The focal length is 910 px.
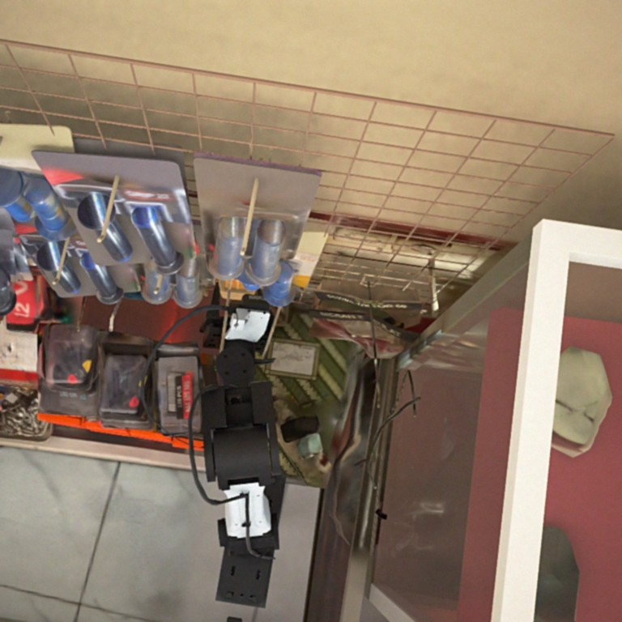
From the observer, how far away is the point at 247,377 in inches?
51.82

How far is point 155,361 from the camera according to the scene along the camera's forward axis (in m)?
1.413

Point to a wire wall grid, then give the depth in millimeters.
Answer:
[593, 133], 732 millimeters

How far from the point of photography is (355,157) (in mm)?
849

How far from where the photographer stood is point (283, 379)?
168.6cm

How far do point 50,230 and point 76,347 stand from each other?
1.256ft

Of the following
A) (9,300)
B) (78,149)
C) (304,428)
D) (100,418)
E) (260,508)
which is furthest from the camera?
(304,428)

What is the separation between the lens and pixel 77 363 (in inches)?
55.55

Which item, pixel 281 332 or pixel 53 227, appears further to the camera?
pixel 281 332

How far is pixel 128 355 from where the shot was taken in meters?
1.416

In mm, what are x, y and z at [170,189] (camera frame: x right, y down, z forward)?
(-147, -127, 954)

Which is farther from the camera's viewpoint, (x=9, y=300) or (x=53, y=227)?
(x=9, y=300)

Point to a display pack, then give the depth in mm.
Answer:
(273, 239), 985 mm

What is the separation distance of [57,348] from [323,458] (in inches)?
20.13

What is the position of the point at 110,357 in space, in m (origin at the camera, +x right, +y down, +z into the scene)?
(-0.310, 0.072, 1.410)

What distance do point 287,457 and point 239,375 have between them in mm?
395

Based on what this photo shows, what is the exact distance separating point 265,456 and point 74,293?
1.422ft

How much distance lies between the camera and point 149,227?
3.269ft

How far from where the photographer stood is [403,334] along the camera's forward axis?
4.523 feet
